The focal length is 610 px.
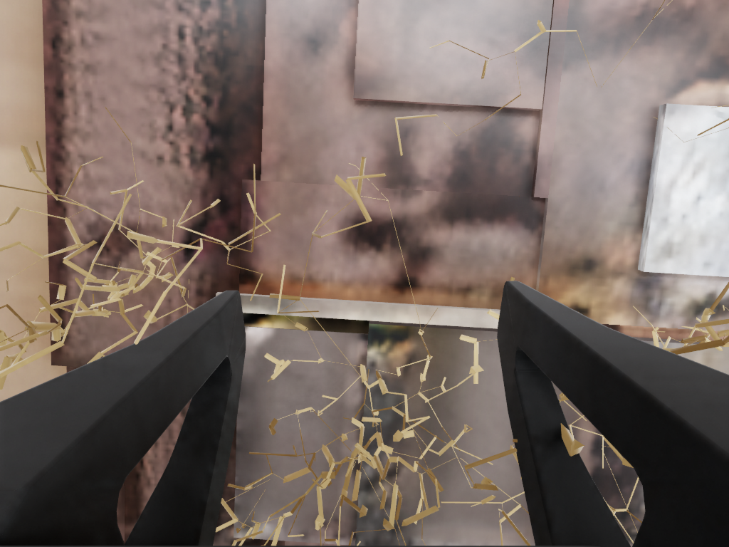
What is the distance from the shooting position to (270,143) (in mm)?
198

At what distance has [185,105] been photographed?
0.660ft

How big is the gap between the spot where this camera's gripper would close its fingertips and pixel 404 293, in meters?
0.080

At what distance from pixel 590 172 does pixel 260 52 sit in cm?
11.3

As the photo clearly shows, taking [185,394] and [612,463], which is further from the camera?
[612,463]

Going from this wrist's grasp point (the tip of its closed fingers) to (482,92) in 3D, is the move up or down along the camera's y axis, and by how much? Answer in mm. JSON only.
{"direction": "up", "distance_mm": 65}

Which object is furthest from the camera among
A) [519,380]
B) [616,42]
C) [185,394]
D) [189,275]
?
[189,275]

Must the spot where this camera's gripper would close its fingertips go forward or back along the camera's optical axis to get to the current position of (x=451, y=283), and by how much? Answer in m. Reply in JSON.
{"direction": "forward", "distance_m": 0.078}

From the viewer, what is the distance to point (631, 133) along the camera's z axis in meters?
0.192

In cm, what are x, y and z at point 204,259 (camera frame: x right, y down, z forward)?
(-5.5, -0.5, 20.9)

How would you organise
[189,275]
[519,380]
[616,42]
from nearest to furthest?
[519,380] → [616,42] → [189,275]

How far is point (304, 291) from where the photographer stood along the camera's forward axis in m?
0.205

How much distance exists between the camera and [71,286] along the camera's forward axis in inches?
8.35

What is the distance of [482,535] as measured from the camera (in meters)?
0.219

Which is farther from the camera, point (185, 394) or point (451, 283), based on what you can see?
point (451, 283)

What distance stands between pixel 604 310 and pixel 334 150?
0.104 m

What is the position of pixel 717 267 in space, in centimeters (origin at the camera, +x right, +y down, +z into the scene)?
(11.2, -0.2, 19.3)

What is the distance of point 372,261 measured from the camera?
203 millimetres

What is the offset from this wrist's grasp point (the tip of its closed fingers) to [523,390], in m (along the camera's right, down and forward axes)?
(0.028, 0.013, -0.016)

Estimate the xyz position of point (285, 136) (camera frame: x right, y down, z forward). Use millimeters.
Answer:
(-26, -45, 198)

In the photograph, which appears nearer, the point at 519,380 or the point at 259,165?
the point at 519,380

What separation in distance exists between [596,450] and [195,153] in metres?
0.172

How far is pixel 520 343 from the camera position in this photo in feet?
0.356

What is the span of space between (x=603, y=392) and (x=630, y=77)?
5.78 inches

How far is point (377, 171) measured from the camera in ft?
0.652

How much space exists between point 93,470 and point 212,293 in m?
0.151

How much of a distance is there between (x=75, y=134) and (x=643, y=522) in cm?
20.1
